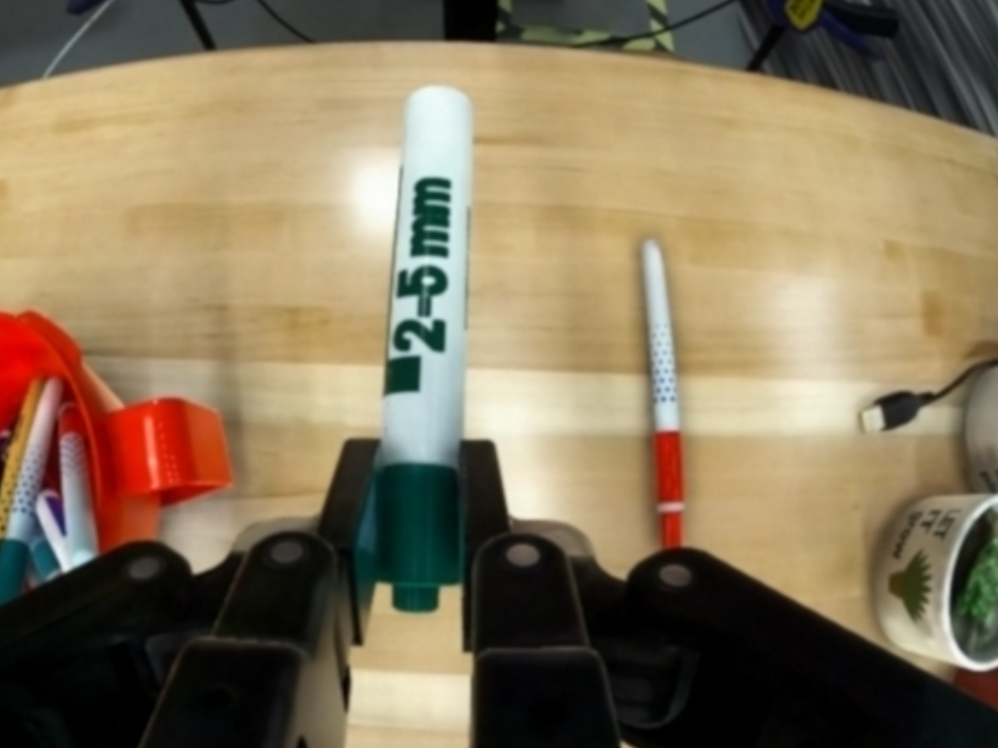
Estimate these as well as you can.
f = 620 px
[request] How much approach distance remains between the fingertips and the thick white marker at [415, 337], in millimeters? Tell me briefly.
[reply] Around 10 millimeters to go.
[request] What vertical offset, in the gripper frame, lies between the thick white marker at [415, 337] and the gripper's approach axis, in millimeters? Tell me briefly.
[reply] It's 26 millimeters up.
